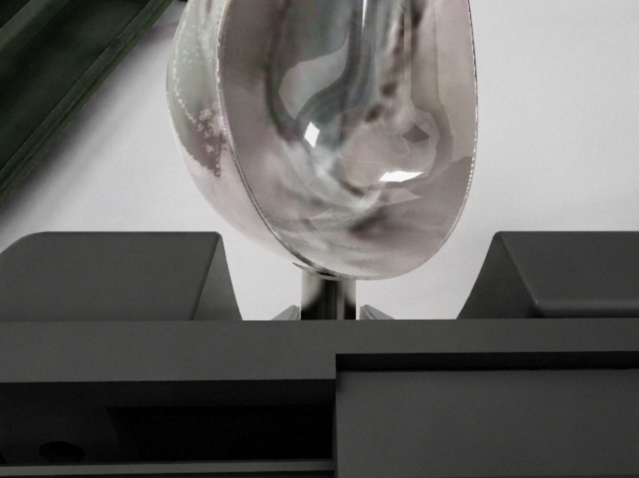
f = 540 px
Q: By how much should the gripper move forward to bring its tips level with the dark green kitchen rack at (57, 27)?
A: I'd say 30.3 cm.
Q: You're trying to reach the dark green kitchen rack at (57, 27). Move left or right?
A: Easy: left.
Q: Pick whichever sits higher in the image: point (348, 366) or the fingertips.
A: In the image, the fingertips appear higher than point (348, 366).
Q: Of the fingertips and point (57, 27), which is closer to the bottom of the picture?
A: The fingertips are closer to the bottom edge than point (57, 27).
